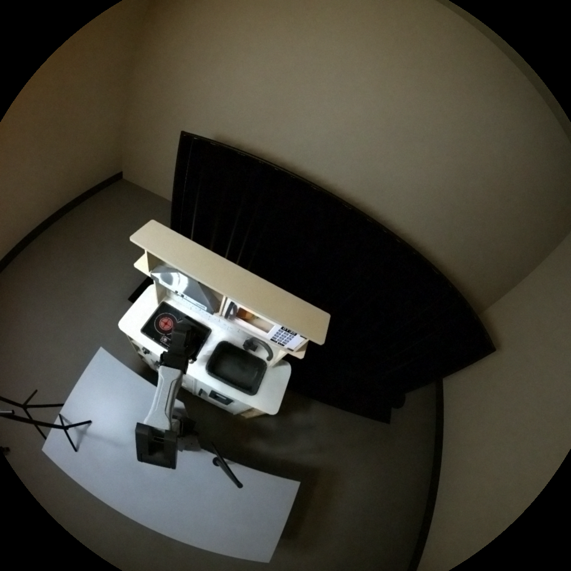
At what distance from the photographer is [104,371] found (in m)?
0.74

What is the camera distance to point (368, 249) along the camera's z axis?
1.32 metres

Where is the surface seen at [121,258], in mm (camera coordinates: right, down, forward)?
(-1375, -226, 1544)

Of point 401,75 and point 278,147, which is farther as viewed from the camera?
point 278,147

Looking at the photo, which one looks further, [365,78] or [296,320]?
[365,78]

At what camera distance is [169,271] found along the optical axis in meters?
0.71

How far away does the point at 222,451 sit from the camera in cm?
107.3

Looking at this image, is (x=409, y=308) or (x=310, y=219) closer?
(x=310, y=219)

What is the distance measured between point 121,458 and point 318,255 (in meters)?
1.56

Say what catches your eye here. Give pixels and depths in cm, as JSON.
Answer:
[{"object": "sink basin", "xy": [237, 367], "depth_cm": 97.4}]

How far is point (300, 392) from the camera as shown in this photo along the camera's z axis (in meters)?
1.50

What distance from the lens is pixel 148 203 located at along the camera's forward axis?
6.614ft

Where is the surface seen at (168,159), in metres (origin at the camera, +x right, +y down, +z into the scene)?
(-1.170, -1.254, 1.808)

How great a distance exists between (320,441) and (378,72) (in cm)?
253.8

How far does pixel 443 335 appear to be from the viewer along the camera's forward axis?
1357mm

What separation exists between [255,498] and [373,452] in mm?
1166

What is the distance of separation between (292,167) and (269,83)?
70.3 centimetres

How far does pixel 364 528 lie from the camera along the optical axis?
35.85 inches
